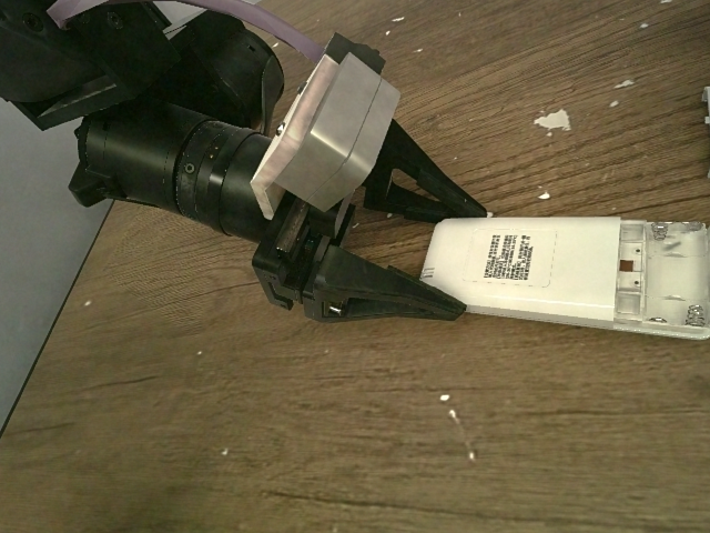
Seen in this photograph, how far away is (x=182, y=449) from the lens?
0.859 ft

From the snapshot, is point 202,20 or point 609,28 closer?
point 202,20

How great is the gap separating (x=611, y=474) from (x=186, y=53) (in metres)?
0.282

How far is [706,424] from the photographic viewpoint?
14.2cm

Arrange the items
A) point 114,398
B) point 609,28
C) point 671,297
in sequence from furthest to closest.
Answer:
point 114,398 > point 609,28 > point 671,297

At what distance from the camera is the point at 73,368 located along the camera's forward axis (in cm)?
36.7

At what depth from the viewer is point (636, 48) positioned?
0.788 feet

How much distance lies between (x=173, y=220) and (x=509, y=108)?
330mm

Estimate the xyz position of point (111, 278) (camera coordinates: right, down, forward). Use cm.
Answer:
(-24.3, 1.2, 41.3)

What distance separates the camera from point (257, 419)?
0.802ft

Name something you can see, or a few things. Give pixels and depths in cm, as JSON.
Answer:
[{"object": "white remote control", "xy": [582, 282], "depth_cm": 17.0}]

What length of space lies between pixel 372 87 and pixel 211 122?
111mm

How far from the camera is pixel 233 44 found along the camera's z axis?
0.245 metres

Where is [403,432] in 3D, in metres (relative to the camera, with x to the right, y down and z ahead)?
(0.025, 0.084, 0.198)

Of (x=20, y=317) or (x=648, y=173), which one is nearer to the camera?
(x=648, y=173)

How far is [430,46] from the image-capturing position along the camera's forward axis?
34.8 centimetres

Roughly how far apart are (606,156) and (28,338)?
580mm

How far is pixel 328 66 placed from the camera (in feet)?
0.453
